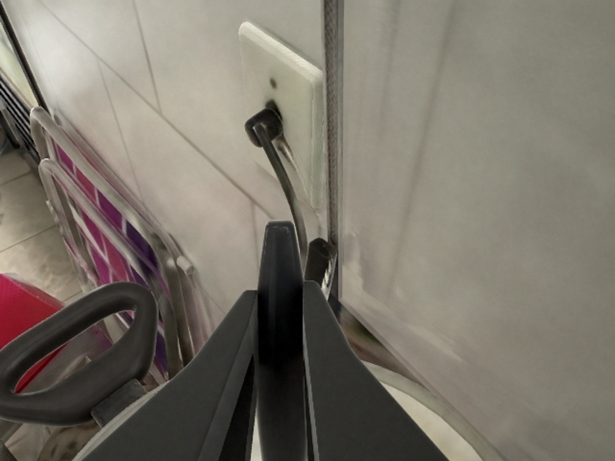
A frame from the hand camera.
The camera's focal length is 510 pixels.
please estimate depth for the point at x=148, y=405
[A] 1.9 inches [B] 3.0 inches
[B]
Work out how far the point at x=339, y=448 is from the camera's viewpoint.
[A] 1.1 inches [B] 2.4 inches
[B]
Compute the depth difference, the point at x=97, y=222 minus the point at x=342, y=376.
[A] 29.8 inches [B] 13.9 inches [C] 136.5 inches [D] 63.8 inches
[A]
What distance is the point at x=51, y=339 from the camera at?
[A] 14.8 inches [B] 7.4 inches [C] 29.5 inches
[B]
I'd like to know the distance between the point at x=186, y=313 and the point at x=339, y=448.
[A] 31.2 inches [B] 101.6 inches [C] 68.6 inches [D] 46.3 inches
[A]
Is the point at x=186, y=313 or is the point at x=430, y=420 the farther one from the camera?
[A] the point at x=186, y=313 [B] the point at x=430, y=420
[A]
